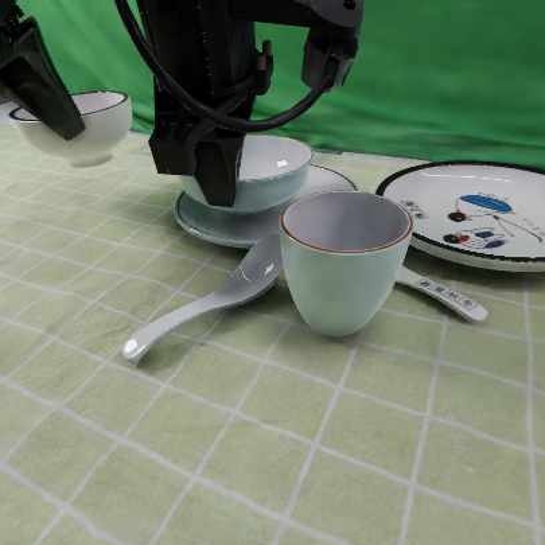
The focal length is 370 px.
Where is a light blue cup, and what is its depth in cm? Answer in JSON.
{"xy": [337, 285], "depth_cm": 19.2}
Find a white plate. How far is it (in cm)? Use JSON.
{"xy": [498, 218], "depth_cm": 32.4}
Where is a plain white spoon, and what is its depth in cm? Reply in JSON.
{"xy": [265, 269], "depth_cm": 28.3}
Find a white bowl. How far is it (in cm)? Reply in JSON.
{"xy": [98, 136], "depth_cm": 33.4}
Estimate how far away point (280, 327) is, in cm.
24.9
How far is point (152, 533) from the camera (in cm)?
16.0
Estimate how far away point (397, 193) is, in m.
0.363
